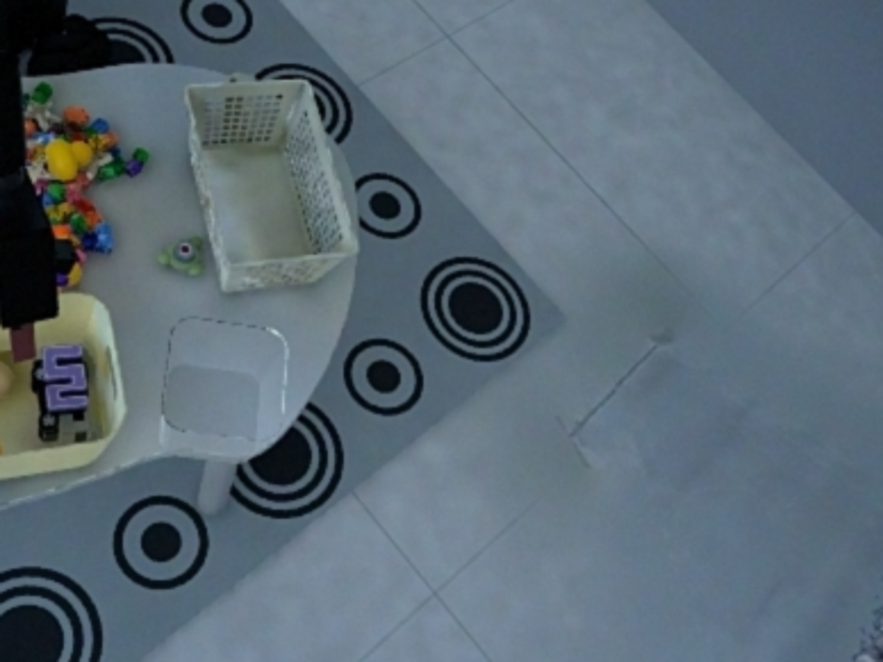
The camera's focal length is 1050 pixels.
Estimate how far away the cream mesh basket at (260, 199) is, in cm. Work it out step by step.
Actual span ~ 25.8 cm
Opposite edges: (243, 70), (293, 283)
Apparent span = sqrt((293 - 243)**2 + (283 - 70)**2) = 219 px
Distance = focal length * actual span / apparent span = 1050 * 25.8 / 219 = 123.7 cm
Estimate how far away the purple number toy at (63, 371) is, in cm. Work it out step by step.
Actual span ~ 7.2 cm
Opposite edges: (61, 345), (68, 413)
Apparent span = sqrt((68 - 61)**2 + (413 - 345)**2) = 68 px
Distance = focal length * actual span / apparent span = 1050 * 7.2 / 68 = 111.2 cm
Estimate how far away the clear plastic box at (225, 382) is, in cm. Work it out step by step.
Actual span ~ 14.7 cm
Opposite edges: (215, 461), (233, 323)
Apparent span = sqrt((233 - 215)**2 + (461 - 323)**2) = 139 px
Distance = focal length * actual span / apparent span = 1050 * 14.7 / 139 = 111.0 cm
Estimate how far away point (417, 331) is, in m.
1.820
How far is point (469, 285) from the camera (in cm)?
189.0
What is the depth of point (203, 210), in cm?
125.9
